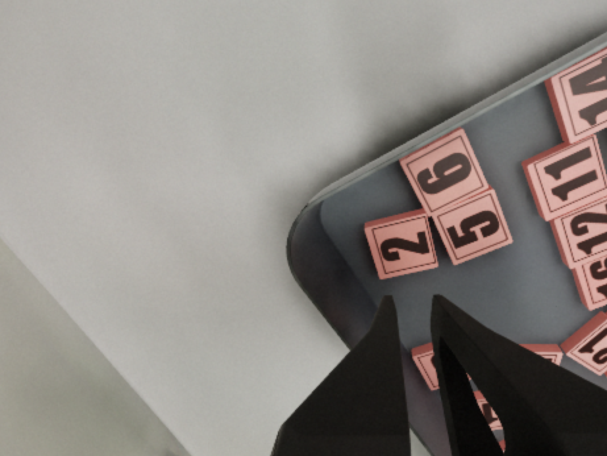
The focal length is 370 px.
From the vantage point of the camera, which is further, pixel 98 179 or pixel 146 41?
pixel 98 179

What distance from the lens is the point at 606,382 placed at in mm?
195

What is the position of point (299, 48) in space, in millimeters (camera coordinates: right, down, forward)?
(0, -74, 152)

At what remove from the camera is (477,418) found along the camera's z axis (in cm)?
9.6

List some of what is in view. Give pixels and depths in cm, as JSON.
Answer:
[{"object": "pink number tile", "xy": [407, 235], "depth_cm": 16.8}]

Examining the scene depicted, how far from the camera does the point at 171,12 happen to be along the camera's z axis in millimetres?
156

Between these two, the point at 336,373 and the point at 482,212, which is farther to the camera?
the point at 482,212

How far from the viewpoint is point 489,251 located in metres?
0.164

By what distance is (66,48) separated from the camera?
169 millimetres

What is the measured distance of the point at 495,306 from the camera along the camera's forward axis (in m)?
0.184

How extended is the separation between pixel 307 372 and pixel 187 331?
0.075 meters

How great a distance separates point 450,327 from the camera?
0.097 meters

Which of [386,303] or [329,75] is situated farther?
[329,75]

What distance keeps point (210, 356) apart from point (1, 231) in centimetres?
12.4

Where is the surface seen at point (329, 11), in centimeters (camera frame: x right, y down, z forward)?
(1.2, -8.6, 14.5)

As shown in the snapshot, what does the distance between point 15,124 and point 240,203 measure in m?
0.103

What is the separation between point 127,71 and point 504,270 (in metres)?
0.197

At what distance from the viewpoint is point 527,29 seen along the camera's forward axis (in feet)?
0.438
